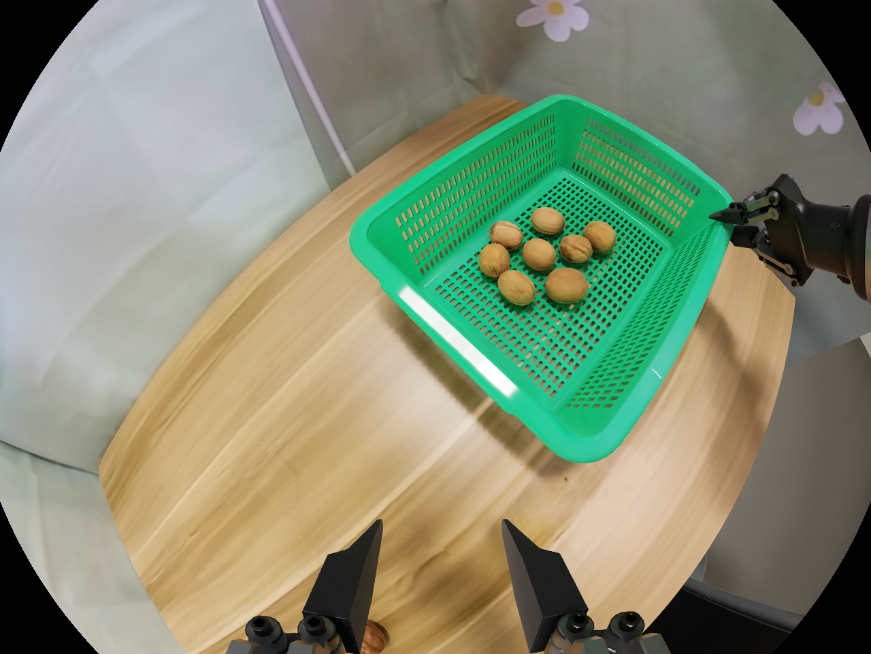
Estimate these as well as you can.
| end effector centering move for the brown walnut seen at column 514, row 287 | right: 7.1 cm, then up: 10.8 cm |
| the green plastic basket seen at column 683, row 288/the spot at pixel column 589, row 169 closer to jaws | the green plastic basket seen at column 683, row 288 |
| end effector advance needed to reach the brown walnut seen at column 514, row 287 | 18.4 cm |
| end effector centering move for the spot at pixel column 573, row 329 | right: 13.4 cm, then up: 6.8 cm |
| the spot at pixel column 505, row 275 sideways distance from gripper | right: 6.4 cm |
